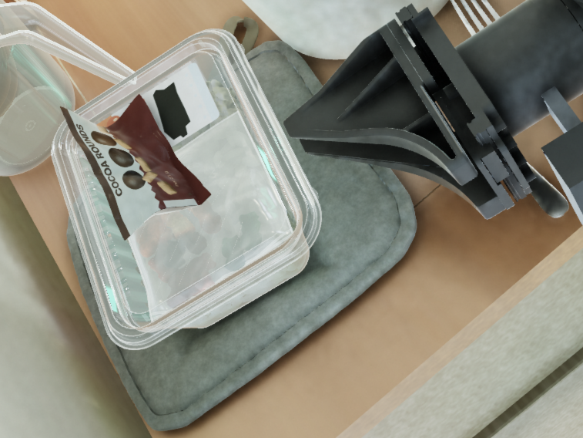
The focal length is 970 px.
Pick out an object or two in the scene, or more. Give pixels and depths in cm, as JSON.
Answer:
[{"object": "clear plastic package", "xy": [312, 223], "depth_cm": 53.9}]

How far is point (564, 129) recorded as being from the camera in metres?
0.482

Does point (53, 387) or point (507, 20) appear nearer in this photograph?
point (507, 20)

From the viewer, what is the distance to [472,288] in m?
0.561

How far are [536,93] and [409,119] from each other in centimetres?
6.6

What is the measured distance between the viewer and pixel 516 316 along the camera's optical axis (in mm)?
690

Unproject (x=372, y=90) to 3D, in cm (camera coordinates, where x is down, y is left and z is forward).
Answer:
(-6.9, -4.4, 52.3)

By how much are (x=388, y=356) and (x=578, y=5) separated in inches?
8.70

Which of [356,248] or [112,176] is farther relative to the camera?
[356,248]

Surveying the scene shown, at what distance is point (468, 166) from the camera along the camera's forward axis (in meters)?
0.474

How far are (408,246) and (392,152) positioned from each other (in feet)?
0.228

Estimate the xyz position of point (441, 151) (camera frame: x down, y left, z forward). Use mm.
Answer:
(-33, -73, 475)

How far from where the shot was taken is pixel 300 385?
0.581 meters

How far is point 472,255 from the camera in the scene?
1.869 ft

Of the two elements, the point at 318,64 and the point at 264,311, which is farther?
the point at 318,64

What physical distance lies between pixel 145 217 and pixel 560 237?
23.4 cm

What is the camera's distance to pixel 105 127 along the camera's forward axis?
60.3 cm

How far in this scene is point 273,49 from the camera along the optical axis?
27.06 inches
